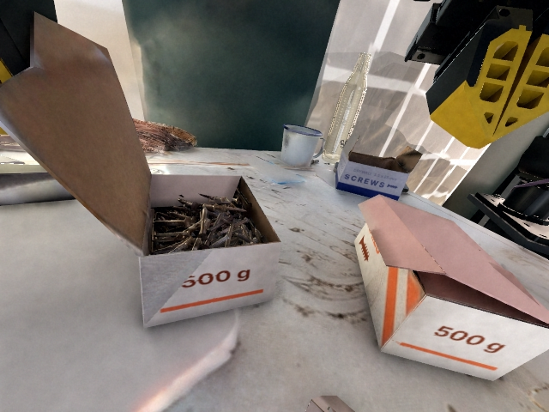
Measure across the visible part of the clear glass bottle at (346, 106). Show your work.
Real size ≈ 5.9 cm
Edges: (336, 103), (360, 112)
Apparent size = √((360 − 336)² + (112 − 103)²) = 26 px
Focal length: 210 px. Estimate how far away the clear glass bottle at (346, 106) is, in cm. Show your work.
Depth = focal length × real size / apparent size = 210 × 5.9 / 26 = 47.7 cm
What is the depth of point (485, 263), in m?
0.152
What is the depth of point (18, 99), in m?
0.063
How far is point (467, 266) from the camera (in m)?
0.131
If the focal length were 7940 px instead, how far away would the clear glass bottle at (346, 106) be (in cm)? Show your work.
Depth = focal length × real size / apparent size = 7940 × 5.9 / 26 = 1801.8 cm
